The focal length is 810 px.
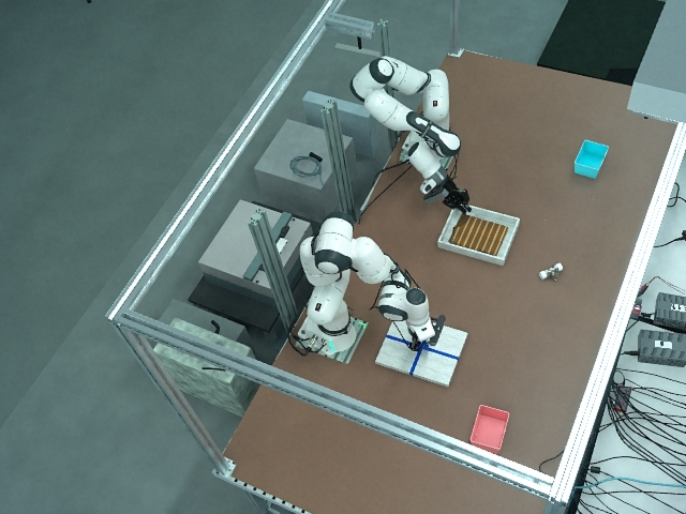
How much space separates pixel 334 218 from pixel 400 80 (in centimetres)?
91.5

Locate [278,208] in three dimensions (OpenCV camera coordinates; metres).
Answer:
(-0.369, -0.278, 4.612)

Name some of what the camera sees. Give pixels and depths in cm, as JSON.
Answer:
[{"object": "pink box", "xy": [495, 424], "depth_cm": 296.9}, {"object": "blue box", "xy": [585, 165], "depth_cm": 359.0}]

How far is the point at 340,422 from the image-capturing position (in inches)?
119.91

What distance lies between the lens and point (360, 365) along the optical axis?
316.8cm

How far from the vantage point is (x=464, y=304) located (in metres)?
3.27

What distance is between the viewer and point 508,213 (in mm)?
3495

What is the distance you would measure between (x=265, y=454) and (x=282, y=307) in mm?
857

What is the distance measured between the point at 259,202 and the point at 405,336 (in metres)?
1.56

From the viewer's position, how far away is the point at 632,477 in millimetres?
2822

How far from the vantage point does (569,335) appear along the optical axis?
3.14 m

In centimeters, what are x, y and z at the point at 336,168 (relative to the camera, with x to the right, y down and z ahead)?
(-3.3, -41.4, 379.9)

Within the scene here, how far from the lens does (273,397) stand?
10.281 ft

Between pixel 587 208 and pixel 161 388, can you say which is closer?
pixel 161 388

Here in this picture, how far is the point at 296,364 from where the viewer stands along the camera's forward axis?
10.509 feet

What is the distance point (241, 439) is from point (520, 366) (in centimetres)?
109.2

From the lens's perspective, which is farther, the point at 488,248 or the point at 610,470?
the point at 488,248

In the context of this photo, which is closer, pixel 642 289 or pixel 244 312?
pixel 642 289
